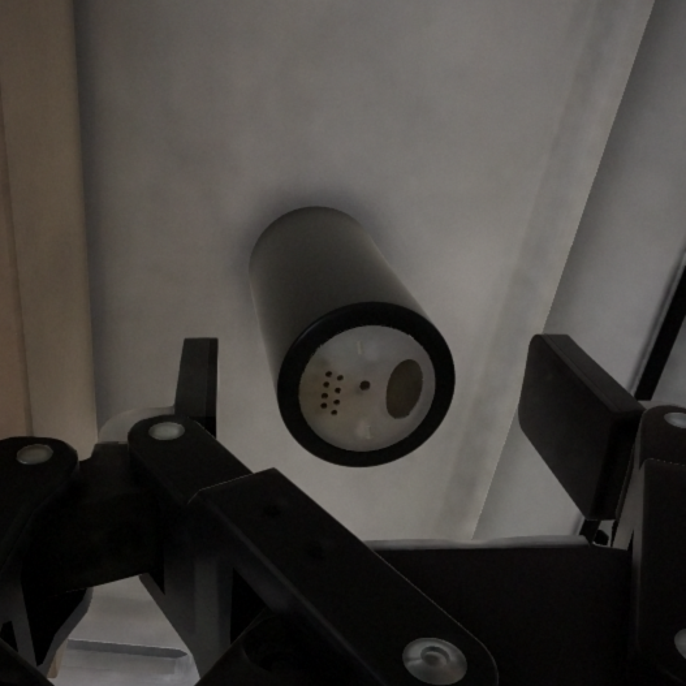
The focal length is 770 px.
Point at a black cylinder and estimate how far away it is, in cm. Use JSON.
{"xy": [350, 358], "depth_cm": 15.7}
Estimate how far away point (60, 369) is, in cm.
20.4
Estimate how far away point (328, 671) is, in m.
0.075
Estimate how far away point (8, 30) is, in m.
0.150
